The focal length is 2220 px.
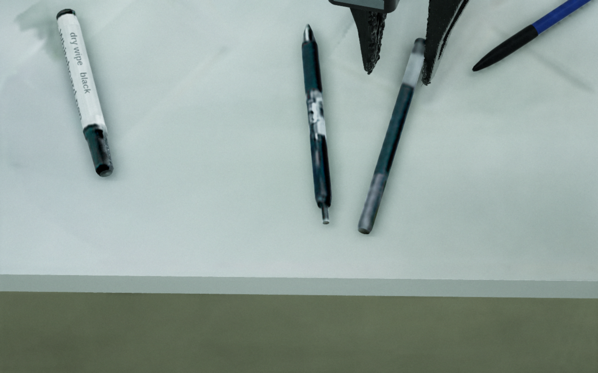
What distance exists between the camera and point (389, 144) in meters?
1.377

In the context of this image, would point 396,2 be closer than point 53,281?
Yes

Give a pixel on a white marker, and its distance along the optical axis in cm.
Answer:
(73, 29), 143.3 cm

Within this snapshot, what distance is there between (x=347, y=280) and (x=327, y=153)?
0.085m

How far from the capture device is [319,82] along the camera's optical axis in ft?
4.602

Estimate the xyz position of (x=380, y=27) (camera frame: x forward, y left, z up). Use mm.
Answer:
(1385, -51, 100)

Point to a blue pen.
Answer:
[569,4]

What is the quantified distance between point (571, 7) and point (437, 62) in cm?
10.5

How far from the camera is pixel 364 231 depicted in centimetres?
135.6

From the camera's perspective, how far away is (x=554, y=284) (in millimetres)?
1339

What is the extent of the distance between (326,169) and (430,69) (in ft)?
0.294

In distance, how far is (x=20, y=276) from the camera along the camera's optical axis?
136.9 centimetres

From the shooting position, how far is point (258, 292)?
137.2cm

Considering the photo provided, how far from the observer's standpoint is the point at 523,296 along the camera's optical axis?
135.6 centimetres

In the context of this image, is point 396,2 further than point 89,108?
No

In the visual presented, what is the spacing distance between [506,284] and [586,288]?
0.160ft

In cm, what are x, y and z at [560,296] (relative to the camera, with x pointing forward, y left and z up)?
(135.4, -16.0, -6.7)

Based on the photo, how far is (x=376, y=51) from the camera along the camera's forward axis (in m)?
1.381
